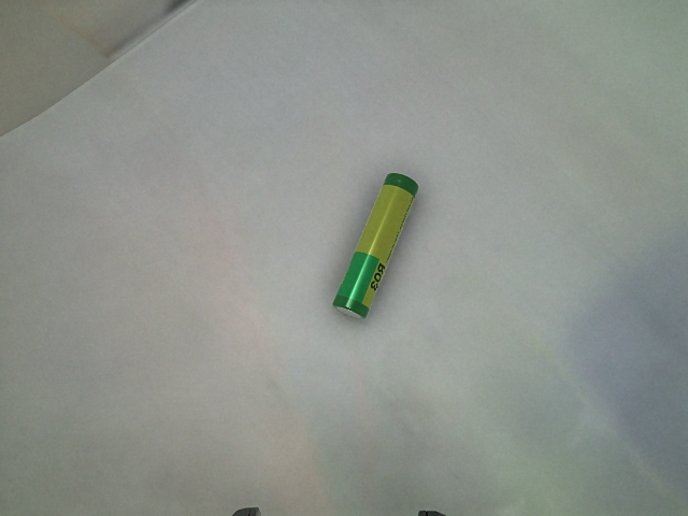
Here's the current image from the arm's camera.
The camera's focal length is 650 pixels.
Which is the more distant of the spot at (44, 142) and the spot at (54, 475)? the spot at (44, 142)
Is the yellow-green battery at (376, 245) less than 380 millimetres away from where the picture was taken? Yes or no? yes
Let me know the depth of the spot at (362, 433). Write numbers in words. one hundred seventy-six millimetres
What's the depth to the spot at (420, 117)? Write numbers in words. two hundred two millimetres
